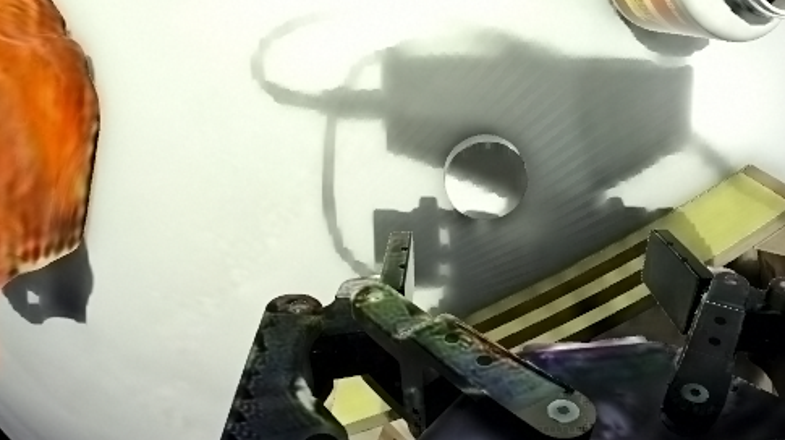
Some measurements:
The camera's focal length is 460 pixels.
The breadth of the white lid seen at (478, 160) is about 3.9 centimeters.
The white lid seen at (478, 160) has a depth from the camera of 21.1 centimeters.
